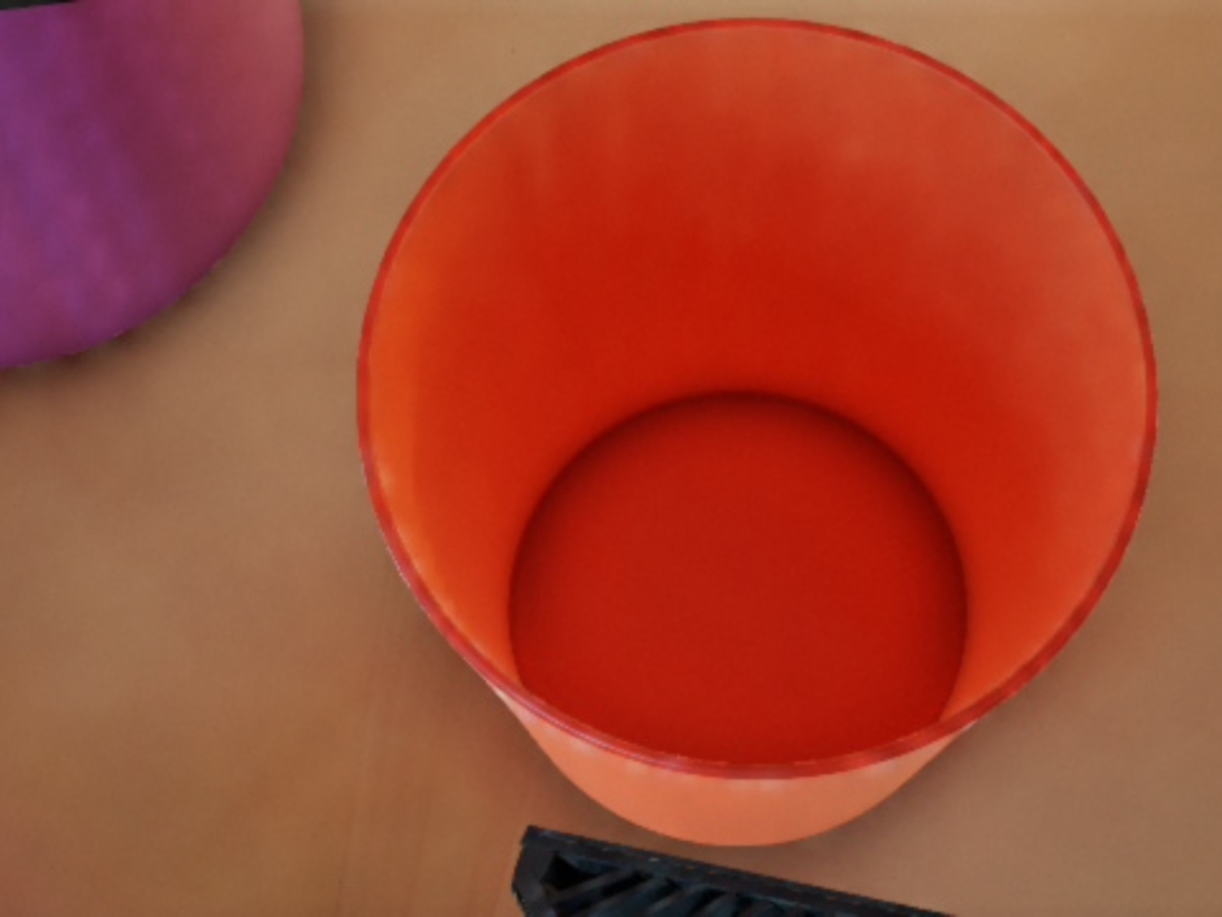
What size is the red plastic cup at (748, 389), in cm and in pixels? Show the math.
Physical size ≈ 7.8 cm
Edge pixels: (500, 104), (1013, 693)
Apparent size = √((1013 − 500)² + (693 − 104)²) = 781 px
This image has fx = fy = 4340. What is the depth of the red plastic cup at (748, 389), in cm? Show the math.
Distance from the camera = focal length × physical size ÷ apparent size = 4340 × 7.8 ÷ 781 = 43.3 cm
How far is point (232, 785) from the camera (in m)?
0.479
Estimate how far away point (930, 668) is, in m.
0.480
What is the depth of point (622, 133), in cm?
43.2
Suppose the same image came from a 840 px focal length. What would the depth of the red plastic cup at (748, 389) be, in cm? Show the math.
Distance from the camera = focal length × physical size ÷ apparent size = 840 × 7.8 ÷ 781 = 8.4 cm
